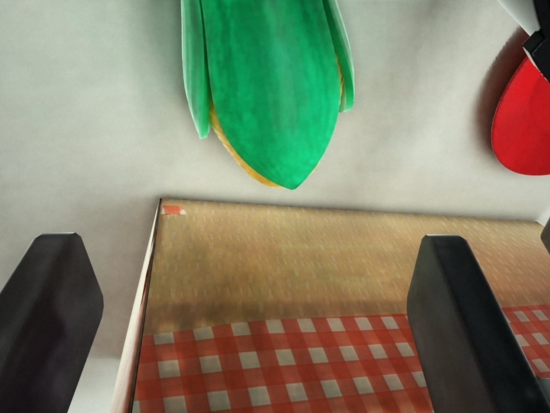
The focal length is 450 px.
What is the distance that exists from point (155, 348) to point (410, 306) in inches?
2.67

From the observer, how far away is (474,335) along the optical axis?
0.061 metres

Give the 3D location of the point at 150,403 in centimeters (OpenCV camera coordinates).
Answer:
(-2.9, 4.6, 10.6)

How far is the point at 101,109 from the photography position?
14.1cm

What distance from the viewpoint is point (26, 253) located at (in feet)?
0.242

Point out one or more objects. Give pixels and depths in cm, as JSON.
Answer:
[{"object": "toy corn", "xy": [230, 46], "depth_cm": 9.4}]

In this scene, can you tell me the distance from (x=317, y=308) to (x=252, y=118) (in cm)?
6.8

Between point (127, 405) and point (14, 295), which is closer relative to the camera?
point (14, 295)

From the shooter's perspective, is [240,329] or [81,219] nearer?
[240,329]

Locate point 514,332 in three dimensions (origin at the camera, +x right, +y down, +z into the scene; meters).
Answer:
(0.089, 0.047, 0.166)

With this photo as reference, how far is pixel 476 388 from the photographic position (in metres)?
0.058

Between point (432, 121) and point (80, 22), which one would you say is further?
point (432, 121)

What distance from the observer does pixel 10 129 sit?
0.138 metres

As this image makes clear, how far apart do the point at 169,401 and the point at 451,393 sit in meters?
0.068

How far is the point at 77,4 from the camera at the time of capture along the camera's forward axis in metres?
0.117

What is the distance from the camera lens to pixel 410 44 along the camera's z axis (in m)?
0.151

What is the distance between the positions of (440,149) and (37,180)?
0.160 m

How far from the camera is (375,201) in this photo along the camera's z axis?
0.689 ft
